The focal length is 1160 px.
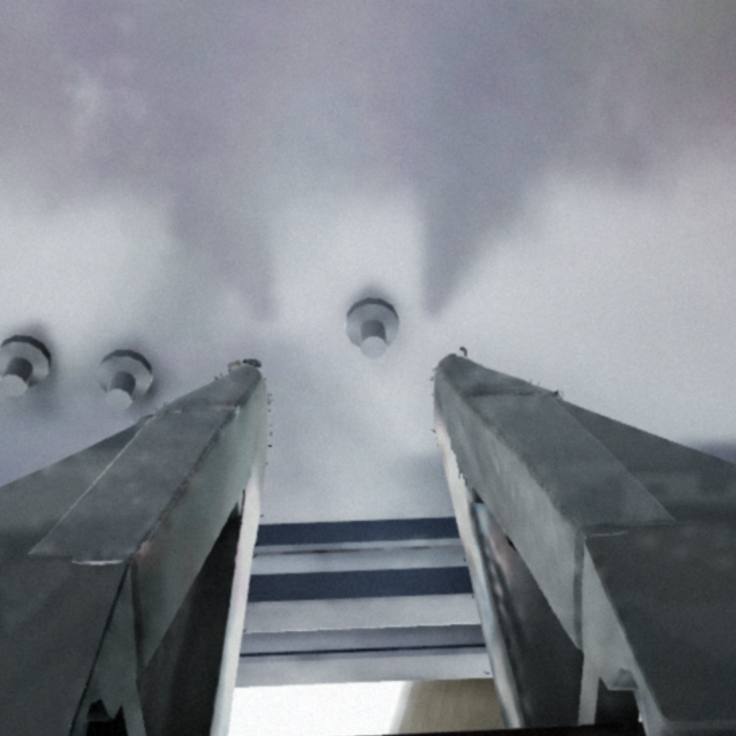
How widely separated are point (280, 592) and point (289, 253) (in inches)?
2.15

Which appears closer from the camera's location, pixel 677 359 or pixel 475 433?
pixel 475 433

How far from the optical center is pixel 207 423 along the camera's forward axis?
13.3 cm

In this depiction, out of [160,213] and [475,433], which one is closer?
[475,433]

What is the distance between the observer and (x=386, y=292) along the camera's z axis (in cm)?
17.8

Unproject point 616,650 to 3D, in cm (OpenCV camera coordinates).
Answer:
(1.8, 2.1, 8.5)

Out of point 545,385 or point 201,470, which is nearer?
point 201,470

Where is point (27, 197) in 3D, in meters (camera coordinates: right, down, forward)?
(-0.049, -0.025, 0.169)

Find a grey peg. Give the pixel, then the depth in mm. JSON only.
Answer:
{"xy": [369, 334], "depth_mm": 173}

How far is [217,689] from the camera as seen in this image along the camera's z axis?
0.13 m

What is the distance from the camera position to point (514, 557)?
0.14 m

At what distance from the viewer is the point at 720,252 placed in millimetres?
176

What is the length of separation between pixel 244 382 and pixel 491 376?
0.107 ft

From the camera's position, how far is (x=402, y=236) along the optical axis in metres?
0.17

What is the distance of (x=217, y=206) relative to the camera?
170mm

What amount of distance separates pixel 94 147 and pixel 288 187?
2.8 centimetres

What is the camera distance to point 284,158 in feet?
0.55

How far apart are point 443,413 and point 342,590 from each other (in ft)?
0.14
